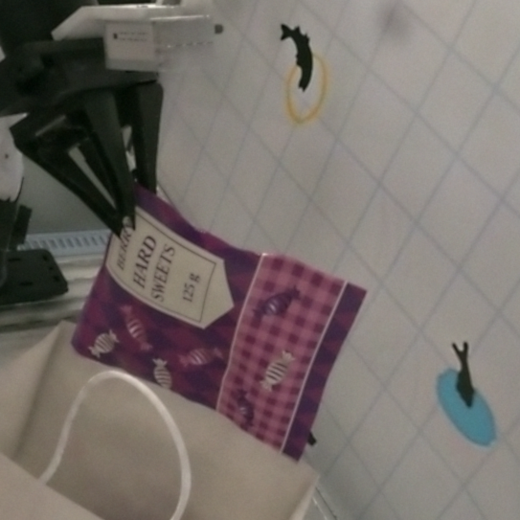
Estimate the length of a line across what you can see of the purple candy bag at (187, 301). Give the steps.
True size ~ 14.4 cm
Edge pixels: (103, 260), (330, 371)
Size in pixels = sqrt((330 - 103)**2 + (371 - 260)**2) = 253 px
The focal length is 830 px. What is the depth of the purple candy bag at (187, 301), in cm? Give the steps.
Depth = focal length * true size / size in pixels = 830 * 14.4 / 253 = 47.2 cm
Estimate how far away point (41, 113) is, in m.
0.43
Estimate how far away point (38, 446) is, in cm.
63.8
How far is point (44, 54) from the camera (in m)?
0.40
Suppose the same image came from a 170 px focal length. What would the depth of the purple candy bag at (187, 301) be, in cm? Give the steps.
Depth = focal length * true size / size in pixels = 170 * 14.4 / 253 = 9.7 cm
